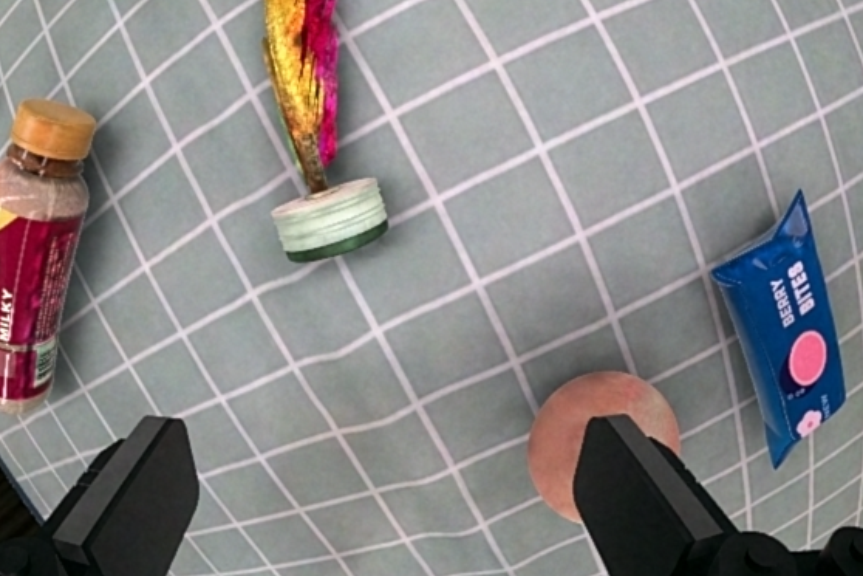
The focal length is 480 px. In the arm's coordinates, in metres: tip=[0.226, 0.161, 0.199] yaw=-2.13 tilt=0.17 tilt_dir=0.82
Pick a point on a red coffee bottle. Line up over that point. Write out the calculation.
Red coffee bottle: pixel (23, 225)
Going straight down, the gripper lands at: (429, 296)
Gap right in the picture ≈ -0.172 m
Gap up in the picture ≈ 0.037 m
Picture right, in the arm's axes = (cos(yaw), sin(yaw)) = (cos(-2.13), sin(-2.13)) = (-0.531, -0.848)
Picture up, in the arm's axes = (-sin(yaw), cos(yaw)) = (0.848, -0.531)
Move = gap right · picture right + gap up · picture up = -0.172 · (-0.531, -0.848) + 0.037 · (0.848, -0.531) = (0.123, 0.126) m
Goal = tip + move = (0.226, 0.161) + (0.123, 0.126) = (0.349, 0.287) m
Distance to move = √(0.123² + 0.126²) = 0.176 m
Lined up to begin with (within 0.02 m)? 0.176 ≥ 0.02, so no
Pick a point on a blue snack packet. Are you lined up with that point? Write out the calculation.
Blue snack packet: pixel (787, 265)
Going straight down, the gripper lands at: (429, 296)
Gap right in the picture ≈ 0.145 m
Gap up in the picture ≈ 0.026 m
Picture right, in the arm's axes = (cos(yaw), sin(yaw)) = (cos(-2.13), sin(-2.13)) = (-0.531, -0.848)
Picture up, in the arm's axes = (-sin(yaw), cos(yaw)) = (0.848, -0.531)
Move = gap right · picture right + gap up · picture up = 0.145 · (-0.531, -0.848) + 0.026 · (0.848, -0.531) = (-0.055, -0.137) m
Goal = tip + move = (0.226, 0.161) + (-0.055, -0.137) = (0.171, 0.024) m
Distance to move = √((-0.055)² + (-0.137)²) = 0.148 m
Lined up (within 0.02 m)? 0.148 ≥ 0.02, so no
